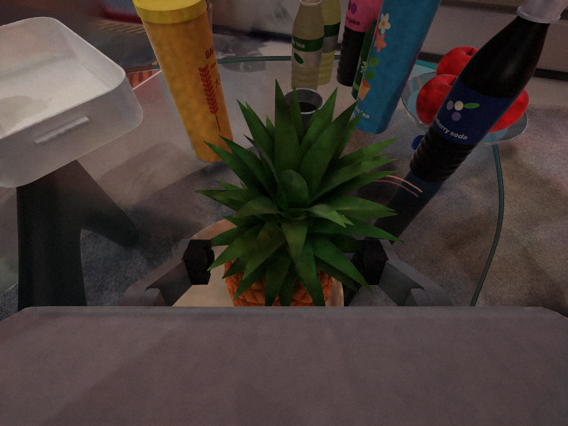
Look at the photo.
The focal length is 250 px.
Is point (x=302, y=51) further left than the gripper is?
A. No B. Yes
A
is the gripper right of point (x=168, y=26)
A. No B. Yes
B
How far does point (x=18, y=163) sit to either side of the jaws?
A. right: 0.360 m B. left: 0.360 m
B
How far does the hand have to reach forward to get level with point (x=168, y=26)?
A. 0.196 m B. 0.099 m
A
What forward distance along the tool axis separates the fingertips from point (x=302, y=51)?
A. 0.379 m B. 0.709 m
A
